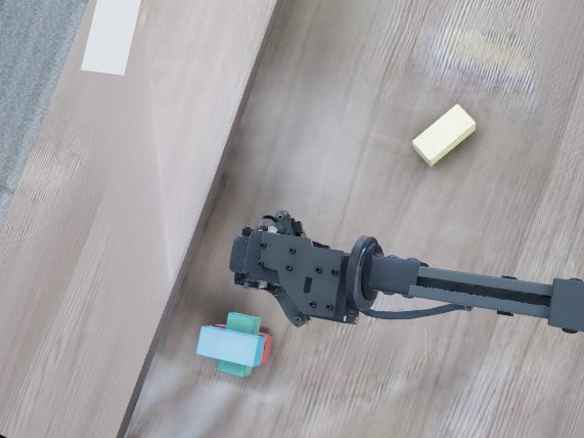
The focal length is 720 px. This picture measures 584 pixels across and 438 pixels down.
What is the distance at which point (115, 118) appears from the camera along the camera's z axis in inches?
28.54

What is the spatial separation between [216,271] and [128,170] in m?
0.167

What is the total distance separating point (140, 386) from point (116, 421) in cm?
3.9

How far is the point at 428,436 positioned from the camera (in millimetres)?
745

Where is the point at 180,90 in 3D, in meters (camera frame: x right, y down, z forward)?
(-0.111, -0.128, 0.714)

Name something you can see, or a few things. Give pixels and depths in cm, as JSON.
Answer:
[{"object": "yellow cuboid", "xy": [436, 134], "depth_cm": 75.7}, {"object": "blue cuboid", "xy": [251, 348], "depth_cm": 70.6}, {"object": "green cuboid", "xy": [236, 322], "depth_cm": 74.2}]

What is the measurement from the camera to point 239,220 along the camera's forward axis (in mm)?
817

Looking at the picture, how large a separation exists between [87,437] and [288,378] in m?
0.218

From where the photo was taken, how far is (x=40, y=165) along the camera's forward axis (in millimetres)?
735

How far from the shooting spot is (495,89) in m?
0.779

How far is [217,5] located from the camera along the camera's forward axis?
719mm

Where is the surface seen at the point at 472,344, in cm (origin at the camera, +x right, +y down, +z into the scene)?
(18.3, 12.8, 74.9)

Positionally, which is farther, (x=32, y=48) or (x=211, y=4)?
(x=32, y=48)

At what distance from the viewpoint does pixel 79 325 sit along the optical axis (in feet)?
2.302

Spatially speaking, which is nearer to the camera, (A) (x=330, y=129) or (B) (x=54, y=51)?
(A) (x=330, y=129)

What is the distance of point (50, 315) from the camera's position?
0.710 m

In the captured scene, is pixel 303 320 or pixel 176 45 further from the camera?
pixel 176 45

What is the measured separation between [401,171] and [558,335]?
0.228 m
